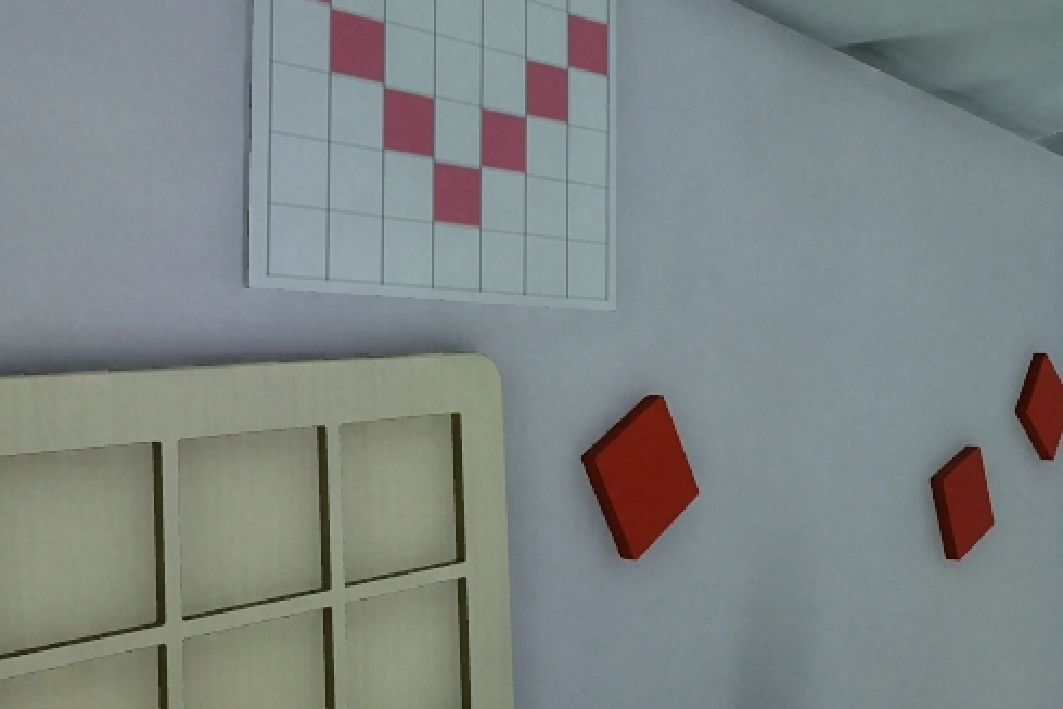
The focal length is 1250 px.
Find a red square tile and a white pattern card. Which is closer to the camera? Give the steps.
Red square tile: at (962, 484), depth ~ 36.7 cm
White pattern card: at (454, 124), depth ~ 23.6 cm
Compare the depths: 23.6 < 36.7
Closer to the camera: white pattern card
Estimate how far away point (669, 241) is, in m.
0.283
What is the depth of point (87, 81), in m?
0.187
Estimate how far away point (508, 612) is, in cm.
23.1
